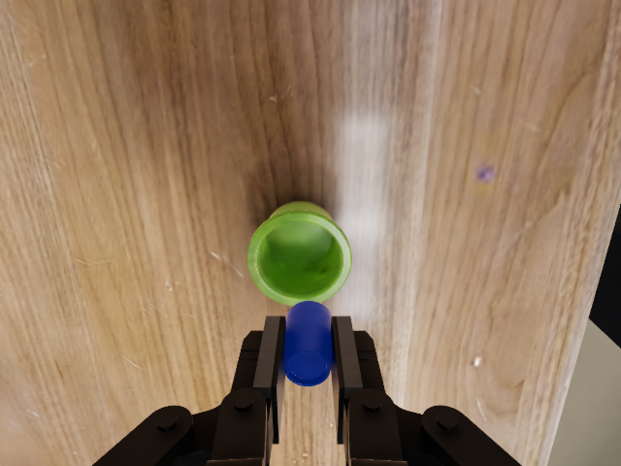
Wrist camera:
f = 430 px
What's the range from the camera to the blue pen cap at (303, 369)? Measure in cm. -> 14.6 centimetres
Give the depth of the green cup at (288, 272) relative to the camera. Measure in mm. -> 238 millimetres
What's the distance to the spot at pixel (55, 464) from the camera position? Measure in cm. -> 31.1 centimetres
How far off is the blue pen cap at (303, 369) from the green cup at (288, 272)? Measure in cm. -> 9.6 centimetres
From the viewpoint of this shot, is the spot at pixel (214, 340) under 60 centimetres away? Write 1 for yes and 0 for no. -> 1
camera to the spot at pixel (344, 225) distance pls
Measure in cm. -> 24.0 centimetres
